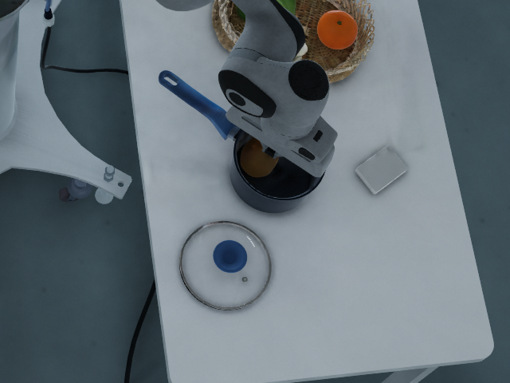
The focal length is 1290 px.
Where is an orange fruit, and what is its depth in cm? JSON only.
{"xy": [337, 35], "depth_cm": 245.3}
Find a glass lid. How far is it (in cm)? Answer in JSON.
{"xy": [229, 278], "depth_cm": 227.4}
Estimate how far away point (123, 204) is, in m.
3.117
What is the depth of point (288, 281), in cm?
231.8
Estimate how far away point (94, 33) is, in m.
3.275
